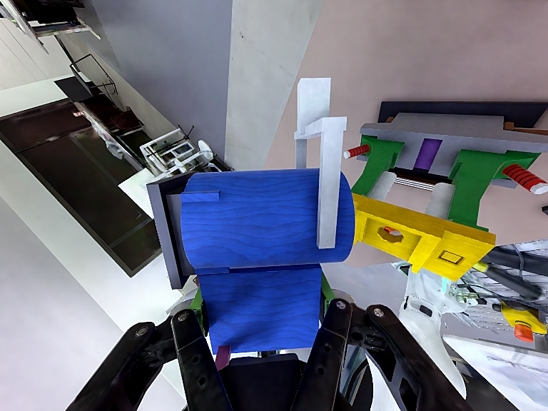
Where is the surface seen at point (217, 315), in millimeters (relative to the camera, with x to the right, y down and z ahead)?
(-36, 70, 117)

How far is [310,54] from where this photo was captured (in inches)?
15.78

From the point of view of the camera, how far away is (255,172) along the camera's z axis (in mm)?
108

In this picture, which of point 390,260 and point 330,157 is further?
point 390,260

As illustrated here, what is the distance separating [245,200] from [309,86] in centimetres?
6.8

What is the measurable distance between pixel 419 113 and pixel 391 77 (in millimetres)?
86

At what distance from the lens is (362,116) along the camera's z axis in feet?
1.354

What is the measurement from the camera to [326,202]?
0.271ft

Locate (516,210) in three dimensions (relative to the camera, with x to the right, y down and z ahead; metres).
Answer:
(0.458, 0.009, 0.345)

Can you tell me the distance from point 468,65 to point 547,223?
32.1 cm

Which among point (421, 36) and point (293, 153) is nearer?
point (421, 36)

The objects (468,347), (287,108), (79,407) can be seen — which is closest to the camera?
(79,407)

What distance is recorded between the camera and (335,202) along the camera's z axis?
0.271 ft

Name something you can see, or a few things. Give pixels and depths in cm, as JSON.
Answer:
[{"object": "blue cylinder block", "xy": [270, 246], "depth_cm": 9.4}, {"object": "column", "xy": [382, 155], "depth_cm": 29.8}, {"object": "bolt", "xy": [520, 172], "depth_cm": 23.1}, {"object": "yellow bridge block", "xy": [424, 247], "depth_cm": 17.9}, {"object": "emergency stop button", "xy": [520, 317], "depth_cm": 57.0}]

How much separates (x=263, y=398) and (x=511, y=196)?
52.6cm

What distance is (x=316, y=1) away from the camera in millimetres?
1024

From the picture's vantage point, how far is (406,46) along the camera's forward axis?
0.994 feet

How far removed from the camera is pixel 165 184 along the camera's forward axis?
0.091 m
